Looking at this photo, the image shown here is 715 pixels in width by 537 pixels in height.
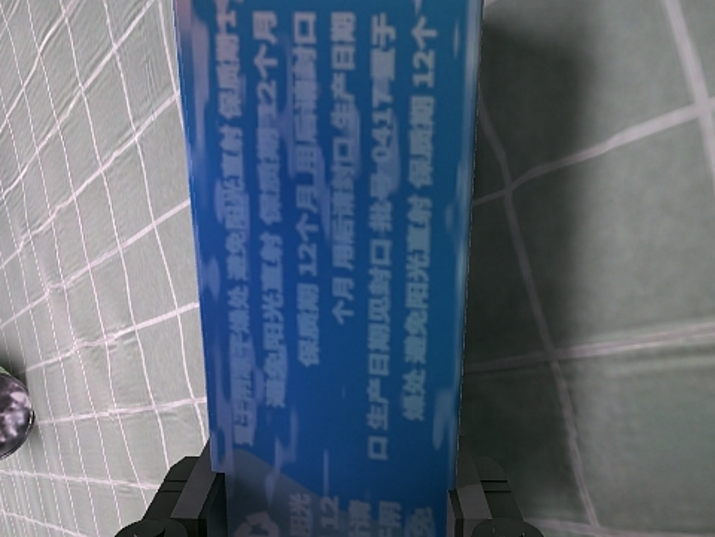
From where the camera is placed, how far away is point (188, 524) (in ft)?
0.446

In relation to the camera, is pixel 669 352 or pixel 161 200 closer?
pixel 669 352

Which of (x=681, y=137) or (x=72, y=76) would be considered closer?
(x=681, y=137)

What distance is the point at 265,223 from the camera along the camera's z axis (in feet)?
0.447

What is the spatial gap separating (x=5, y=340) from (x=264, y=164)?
20.53 inches

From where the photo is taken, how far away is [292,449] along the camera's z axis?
0.148m

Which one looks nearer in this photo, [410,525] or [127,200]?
[410,525]

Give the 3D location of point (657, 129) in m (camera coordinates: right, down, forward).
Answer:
(0.053, -0.025, 0.136)

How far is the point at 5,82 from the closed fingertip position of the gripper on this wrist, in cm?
39.9

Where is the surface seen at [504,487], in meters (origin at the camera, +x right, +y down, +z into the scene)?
(0.029, 0.044, 0.154)

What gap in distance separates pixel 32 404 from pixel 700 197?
1.682ft

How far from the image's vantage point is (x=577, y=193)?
151mm

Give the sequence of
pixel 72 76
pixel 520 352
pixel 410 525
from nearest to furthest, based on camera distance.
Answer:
1. pixel 410 525
2. pixel 520 352
3. pixel 72 76

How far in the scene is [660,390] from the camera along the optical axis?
144 millimetres

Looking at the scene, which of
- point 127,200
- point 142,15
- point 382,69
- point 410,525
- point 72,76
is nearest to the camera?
point 382,69

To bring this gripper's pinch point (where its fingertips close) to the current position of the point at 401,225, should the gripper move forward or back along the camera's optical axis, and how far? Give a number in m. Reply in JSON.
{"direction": "back", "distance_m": 0.037}

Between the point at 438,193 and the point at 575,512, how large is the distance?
81 mm

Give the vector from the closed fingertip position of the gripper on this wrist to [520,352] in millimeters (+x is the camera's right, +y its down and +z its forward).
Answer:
(41, -29, 1)

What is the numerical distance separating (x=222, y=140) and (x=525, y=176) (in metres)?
0.065

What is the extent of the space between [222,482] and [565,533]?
0.077m

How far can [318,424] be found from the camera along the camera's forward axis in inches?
5.72

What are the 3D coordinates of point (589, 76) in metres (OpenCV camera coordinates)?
(0.044, -0.036, 0.145)

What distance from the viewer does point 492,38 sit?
16.1 cm

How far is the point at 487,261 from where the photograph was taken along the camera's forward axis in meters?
0.173

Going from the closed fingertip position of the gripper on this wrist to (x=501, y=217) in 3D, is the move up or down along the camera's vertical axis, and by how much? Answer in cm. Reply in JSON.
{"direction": "up", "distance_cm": 5.9}

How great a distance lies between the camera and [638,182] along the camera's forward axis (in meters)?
0.140

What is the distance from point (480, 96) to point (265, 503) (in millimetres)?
96
